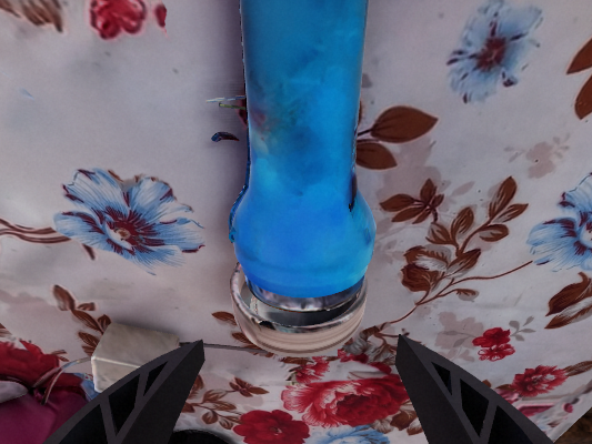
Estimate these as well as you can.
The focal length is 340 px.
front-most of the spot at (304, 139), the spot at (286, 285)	the spot at (304, 139)
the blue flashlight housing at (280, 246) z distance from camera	0.119 metres
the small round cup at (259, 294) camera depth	0.132 metres
